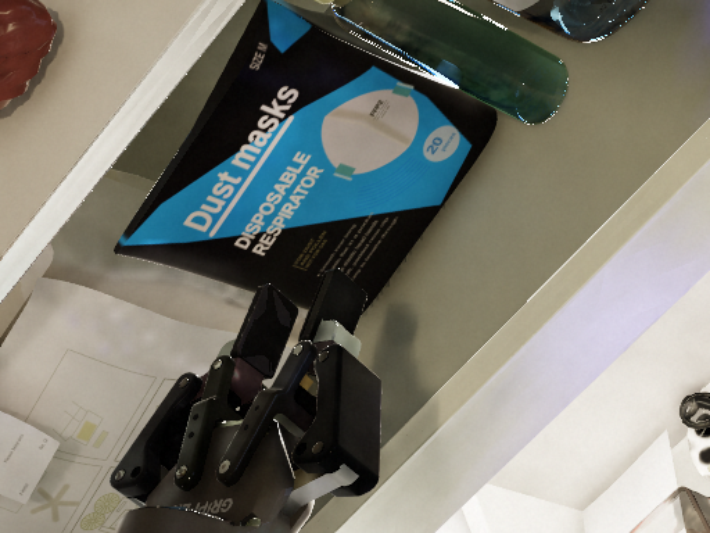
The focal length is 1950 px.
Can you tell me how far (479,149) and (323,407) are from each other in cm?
29.1

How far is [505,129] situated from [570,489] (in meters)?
0.631

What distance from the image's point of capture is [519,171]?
3.232 feet

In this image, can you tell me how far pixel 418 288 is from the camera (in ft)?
3.347

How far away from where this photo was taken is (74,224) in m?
1.003

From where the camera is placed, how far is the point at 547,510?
1562mm

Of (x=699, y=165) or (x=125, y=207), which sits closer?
(x=699, y=165)

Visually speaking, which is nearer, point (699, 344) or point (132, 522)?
point (132, 522)

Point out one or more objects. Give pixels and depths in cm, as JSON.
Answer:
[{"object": "black hair ties", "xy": [705, 401], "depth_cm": 151.1}, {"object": "green bottle", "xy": [513, 78], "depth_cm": 95.2}]

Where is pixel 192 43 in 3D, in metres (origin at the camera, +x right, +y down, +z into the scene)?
(-0.066, -0.090, 0.785)

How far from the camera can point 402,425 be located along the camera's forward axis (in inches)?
39.31

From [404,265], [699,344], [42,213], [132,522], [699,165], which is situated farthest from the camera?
[699,344]

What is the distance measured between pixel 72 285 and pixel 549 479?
684 millimetres

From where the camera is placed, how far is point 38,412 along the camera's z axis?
1.001 metres

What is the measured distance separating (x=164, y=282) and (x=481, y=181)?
0.174 m

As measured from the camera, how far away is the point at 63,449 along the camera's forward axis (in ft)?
3.360

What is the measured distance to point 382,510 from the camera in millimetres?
1012

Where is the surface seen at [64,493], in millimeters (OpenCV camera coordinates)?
(-156, 122, 1046)
